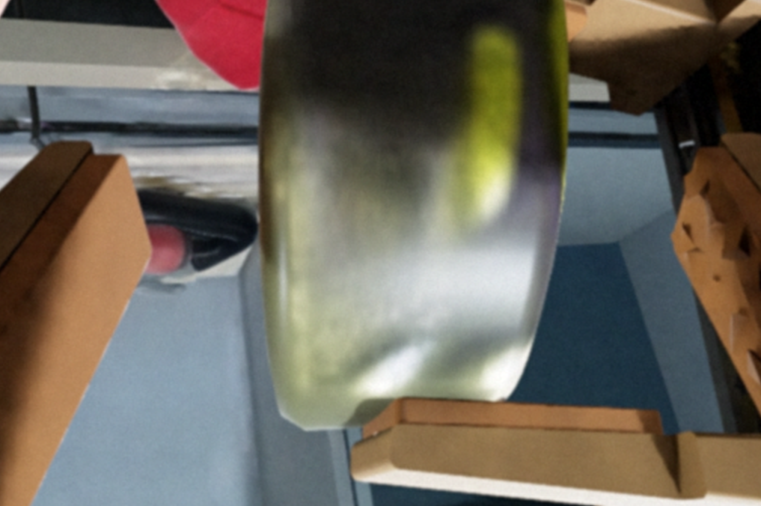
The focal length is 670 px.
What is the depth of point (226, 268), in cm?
121.3
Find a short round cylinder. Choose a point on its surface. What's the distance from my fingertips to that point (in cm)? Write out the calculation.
Where the fingertips would meet: pixel (408, 199), depth ≈ 6.7 cm
Short round cylinder: pixel (378, 283), depth ≈ 6.1 cm
Forward = object depth − fingertip depth = 6.1 − 6.7 = -0.6 cm
Right of the fingertips ≈ -0.3 cm
Down from the fingertips ≈ 0.7 cm
Distance = √(forward² + right² + down²) = √((-0.6)² + (-0.3)² + 0.7²) = 1.0 cm
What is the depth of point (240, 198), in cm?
98.1
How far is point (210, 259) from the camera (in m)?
1.001
